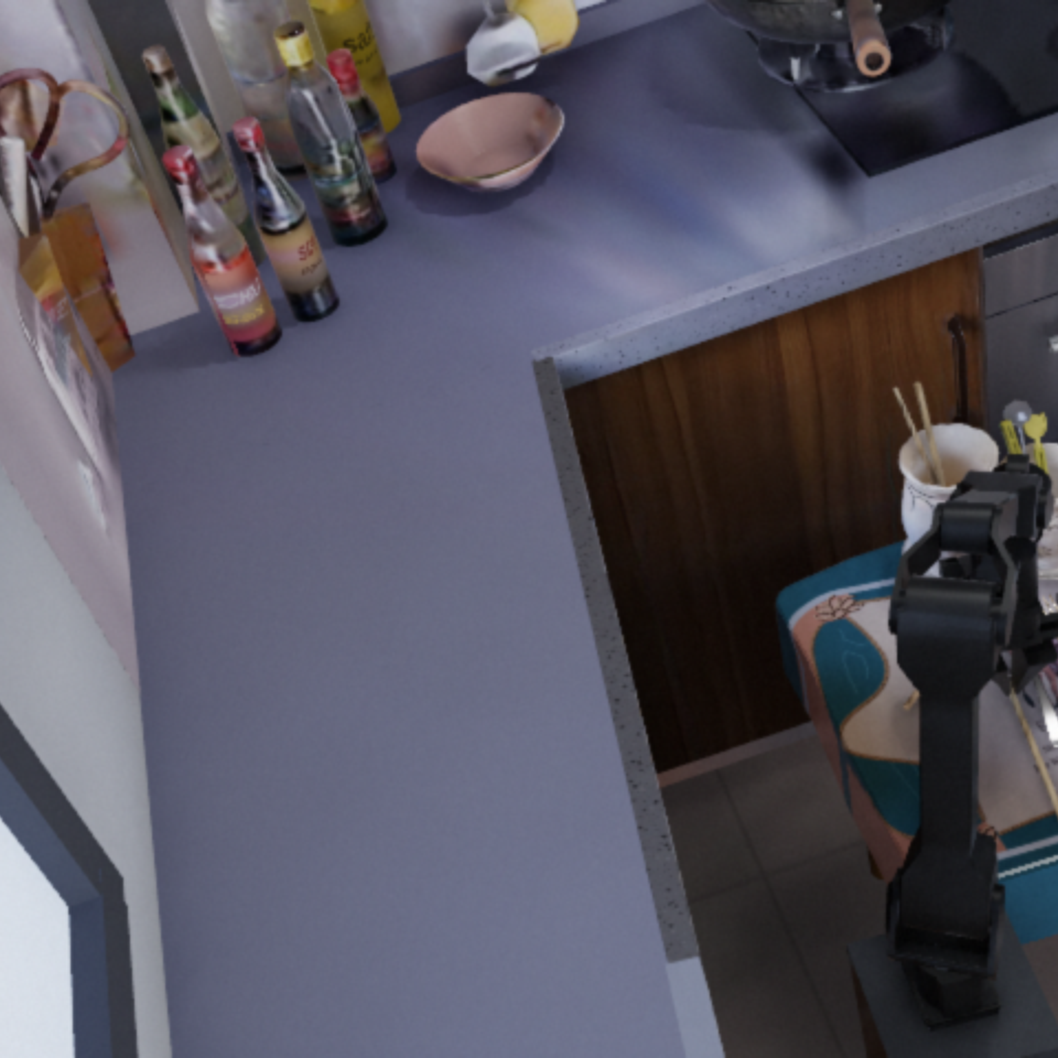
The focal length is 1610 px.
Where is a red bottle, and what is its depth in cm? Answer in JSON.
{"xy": [230, 300], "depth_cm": 170.4}
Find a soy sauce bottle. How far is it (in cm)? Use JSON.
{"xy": [311, 298], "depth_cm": 175.2}
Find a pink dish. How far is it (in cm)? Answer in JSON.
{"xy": [503, 146], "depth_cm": 192.4}
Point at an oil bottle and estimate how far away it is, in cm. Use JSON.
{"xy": [355, 221], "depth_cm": 183.7}
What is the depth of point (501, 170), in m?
1.888
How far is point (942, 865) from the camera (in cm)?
126.2
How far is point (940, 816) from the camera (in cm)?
124.5
